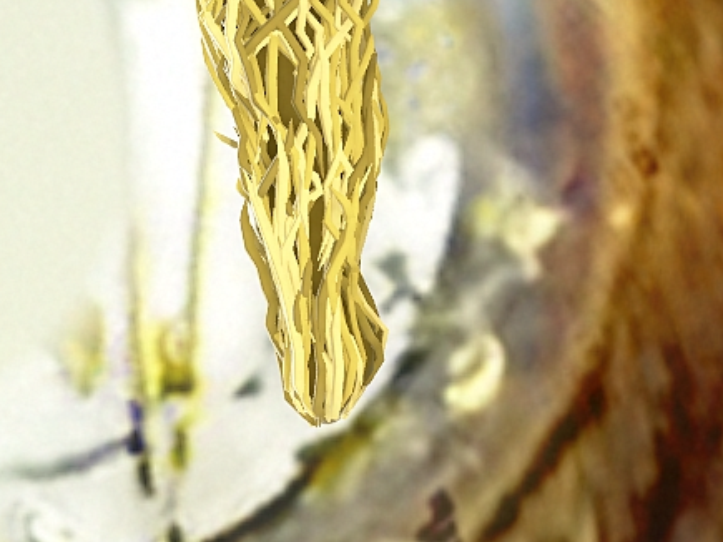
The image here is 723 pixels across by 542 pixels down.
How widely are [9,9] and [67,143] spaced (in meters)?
0.035

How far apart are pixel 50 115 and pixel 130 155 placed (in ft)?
0.070

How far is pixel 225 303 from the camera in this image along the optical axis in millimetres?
284

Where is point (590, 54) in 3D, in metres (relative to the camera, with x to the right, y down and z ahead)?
(0.054, -0.051, 0.259)

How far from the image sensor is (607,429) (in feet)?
0.825

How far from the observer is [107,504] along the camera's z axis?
29.3 centimetres

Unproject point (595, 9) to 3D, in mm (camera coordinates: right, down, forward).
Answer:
(54, -60, 255)

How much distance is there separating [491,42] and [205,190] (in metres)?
0.079

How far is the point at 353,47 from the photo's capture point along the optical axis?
0.258 meters

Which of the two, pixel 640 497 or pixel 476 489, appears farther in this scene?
pixel 476 489

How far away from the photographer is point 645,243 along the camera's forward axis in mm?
251

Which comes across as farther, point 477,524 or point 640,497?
point 477,524

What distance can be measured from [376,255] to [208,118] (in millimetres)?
53

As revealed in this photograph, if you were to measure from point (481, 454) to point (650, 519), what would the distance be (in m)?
0.059

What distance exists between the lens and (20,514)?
294 millimetres

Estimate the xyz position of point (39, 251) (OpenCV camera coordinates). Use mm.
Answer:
(-80, -5, 282)

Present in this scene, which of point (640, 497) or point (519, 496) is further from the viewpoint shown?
point (519, 496)

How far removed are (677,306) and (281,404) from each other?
0.342 feet

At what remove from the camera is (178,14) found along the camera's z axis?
271mm

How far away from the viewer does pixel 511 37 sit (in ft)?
0.879

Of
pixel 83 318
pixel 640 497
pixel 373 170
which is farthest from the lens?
pixel 83 318

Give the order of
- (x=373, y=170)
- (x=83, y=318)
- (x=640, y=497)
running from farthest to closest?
(x=83, y=318) → (x=373, y=170) → (x=640, y=497)

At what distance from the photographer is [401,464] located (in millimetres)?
286
